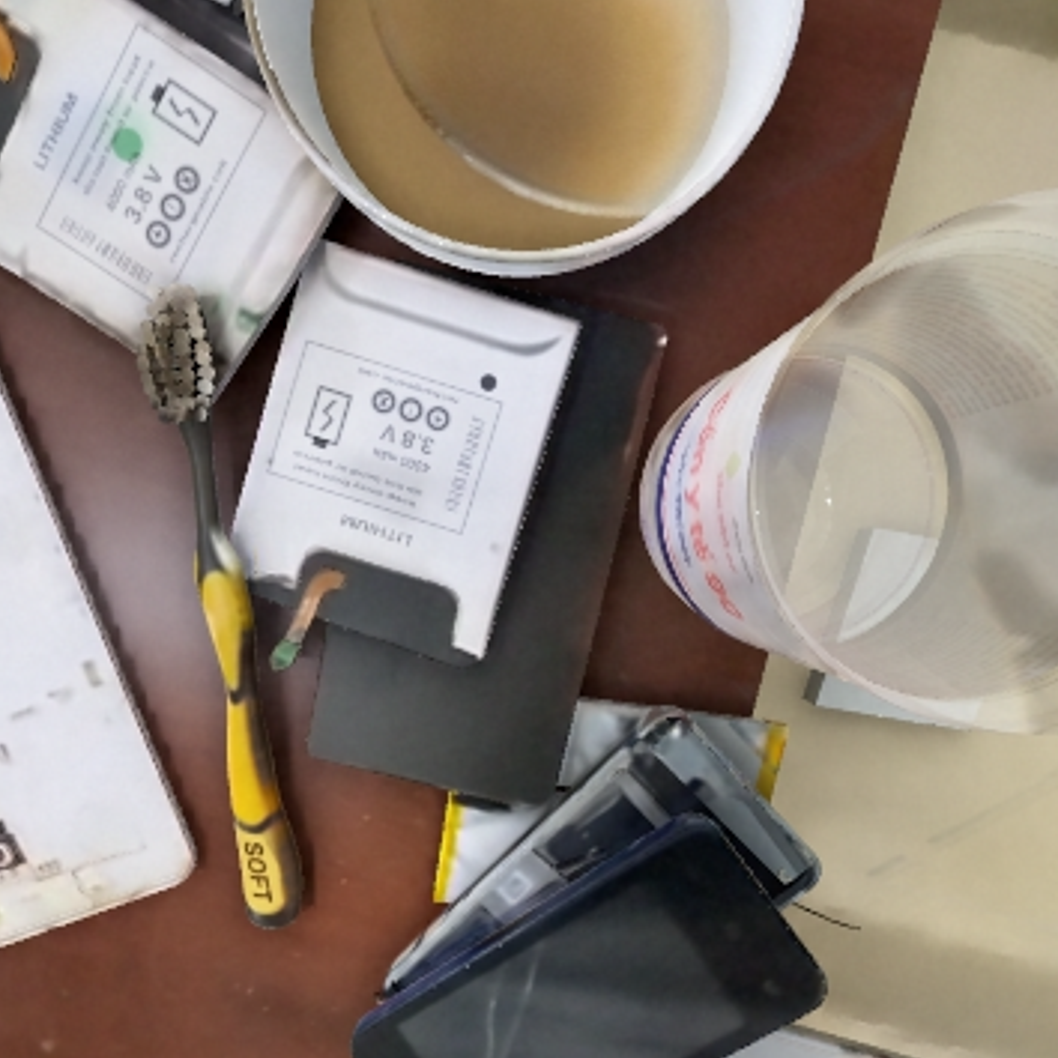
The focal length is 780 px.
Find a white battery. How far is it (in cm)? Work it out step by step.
Position in the image: (396, 524)
Edge pixels: (344, 627), (448, 277)
Span in the image = sqrt((448 - 344)^2 + (627 - 277)^2) = 365 px
Actual span: about 9.6 cm
Depth = focal length * actual span / span in the image = 780 * 9.6 / 365 = 20.5 cm
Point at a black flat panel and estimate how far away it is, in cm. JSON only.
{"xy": [446, 730], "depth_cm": 21.6}
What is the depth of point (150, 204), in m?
0.195
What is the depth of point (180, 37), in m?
0.188
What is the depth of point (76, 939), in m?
0.231
